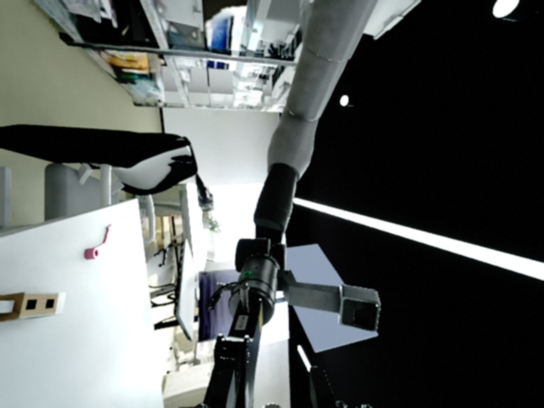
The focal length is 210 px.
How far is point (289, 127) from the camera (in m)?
0.44
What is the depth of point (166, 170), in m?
1.13
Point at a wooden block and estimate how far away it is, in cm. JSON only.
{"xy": [8, 309], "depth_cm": 23.5}
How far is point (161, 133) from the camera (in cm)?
86.2
